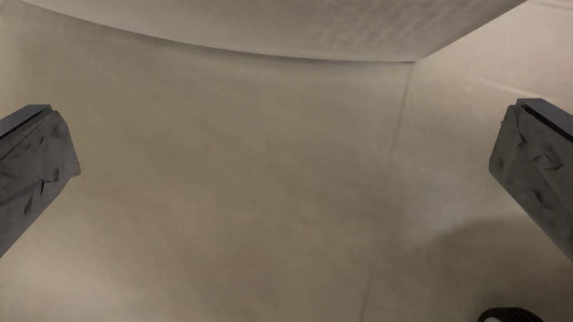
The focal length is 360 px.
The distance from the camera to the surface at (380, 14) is 30 centimeters.
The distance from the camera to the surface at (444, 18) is 31 centimeters.
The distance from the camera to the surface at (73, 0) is 39 centimeters.
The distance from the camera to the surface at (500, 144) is 7 centimeters.
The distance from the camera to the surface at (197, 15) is 35 centimeters.
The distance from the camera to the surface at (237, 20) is 35 centimeters.
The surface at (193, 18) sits 37 centimeters from the camera.
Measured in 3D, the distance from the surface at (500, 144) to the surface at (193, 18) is 36 centimeters.
